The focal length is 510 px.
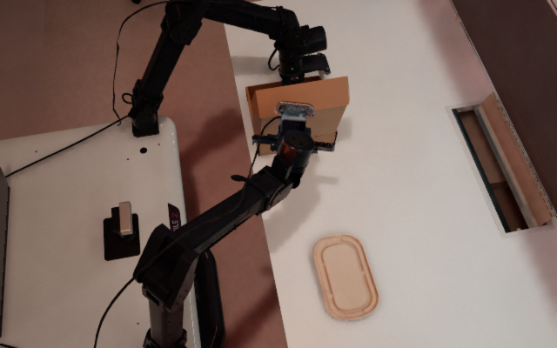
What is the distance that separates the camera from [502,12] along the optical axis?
1.302 m

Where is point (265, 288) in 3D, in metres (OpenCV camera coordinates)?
(-0.051, 0.433, 1.934)

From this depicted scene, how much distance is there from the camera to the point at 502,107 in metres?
1.402

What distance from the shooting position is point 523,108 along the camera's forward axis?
1.287 metres

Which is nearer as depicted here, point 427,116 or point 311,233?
point 311,233

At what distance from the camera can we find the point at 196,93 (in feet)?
7.777

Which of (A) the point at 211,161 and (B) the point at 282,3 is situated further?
(A) the point at 211,161

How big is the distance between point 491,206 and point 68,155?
109.1cm

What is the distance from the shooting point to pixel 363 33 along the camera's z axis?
5.041 feet

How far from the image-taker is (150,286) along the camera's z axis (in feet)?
2.600

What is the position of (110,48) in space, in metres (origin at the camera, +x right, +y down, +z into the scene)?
(-0.825, -0.616, 2.507)

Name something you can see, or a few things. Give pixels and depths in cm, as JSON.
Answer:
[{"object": "beige lid", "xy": [345, 277], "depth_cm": 117.3}]

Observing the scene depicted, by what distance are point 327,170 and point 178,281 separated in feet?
2.108

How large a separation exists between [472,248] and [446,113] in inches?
15.24

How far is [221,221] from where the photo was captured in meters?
0.826

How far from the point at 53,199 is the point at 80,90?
1.241 meters

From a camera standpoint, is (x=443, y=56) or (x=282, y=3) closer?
(x=443, y=56)

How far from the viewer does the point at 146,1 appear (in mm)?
2655
